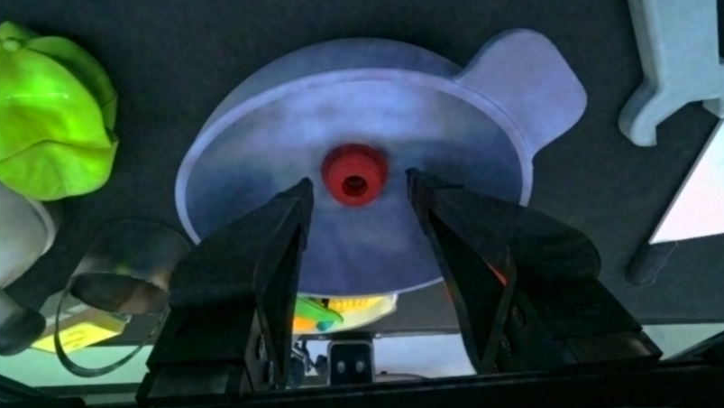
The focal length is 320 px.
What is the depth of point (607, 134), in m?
0.16
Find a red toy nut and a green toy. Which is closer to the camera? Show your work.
Red toy nut: at (372, 182), depth ≈ 15.2 cm
Green toy: at (36, 90), depth ≈ 9.7 cm
Compare the depths: 9.7 < 15.2
Closer to the camera: green toy
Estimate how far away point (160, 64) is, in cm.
13.0
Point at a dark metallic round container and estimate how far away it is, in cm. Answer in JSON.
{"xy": [132, 263], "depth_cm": 17.6}
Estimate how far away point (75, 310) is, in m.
0.22
